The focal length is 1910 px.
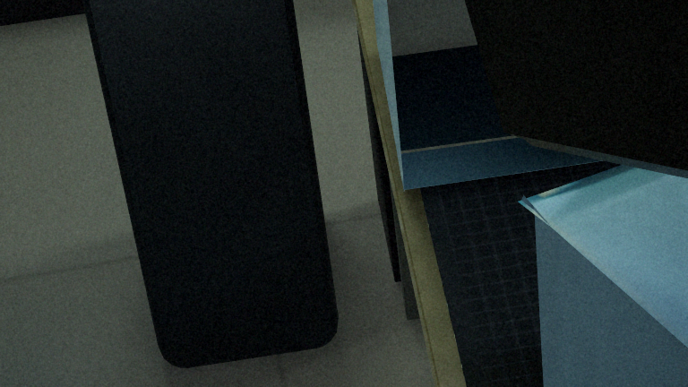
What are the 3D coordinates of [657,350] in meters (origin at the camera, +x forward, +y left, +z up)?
(0.667, -0.109, -0.055)

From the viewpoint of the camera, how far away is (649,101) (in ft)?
1.79

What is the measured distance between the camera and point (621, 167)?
740 mm

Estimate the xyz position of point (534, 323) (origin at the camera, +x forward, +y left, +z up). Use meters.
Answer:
(0.905, -0.090, -0.062)

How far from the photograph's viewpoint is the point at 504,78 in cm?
58.6

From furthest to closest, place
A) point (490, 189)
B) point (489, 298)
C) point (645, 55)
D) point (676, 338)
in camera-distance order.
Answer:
point (490, 189), point (489, 298), point (676, 338), point (645, 55)

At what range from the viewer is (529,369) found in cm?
88.0

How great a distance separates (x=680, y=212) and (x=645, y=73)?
17.6 centimetres

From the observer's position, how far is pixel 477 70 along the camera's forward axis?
1081 mm

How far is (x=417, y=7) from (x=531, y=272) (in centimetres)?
21.3

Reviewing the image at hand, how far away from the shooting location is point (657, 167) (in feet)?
1.88

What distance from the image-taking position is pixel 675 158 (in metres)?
0.55

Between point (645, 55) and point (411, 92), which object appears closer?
point (645, 55)

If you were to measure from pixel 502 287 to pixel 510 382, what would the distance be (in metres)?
0.07

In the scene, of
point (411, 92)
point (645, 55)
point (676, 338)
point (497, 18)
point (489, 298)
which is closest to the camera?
point (645, 55)

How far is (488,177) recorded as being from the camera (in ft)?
3.29

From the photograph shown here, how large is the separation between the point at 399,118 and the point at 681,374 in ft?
1.36

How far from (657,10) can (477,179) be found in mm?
482

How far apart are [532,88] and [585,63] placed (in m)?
0.03

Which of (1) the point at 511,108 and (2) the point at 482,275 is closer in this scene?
(1) the point at 511,108

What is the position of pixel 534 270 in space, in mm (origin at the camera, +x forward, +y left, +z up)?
(937, -93, -38)

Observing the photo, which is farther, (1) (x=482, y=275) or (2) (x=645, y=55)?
(1) (x=482, y=275)

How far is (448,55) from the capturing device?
1096mm
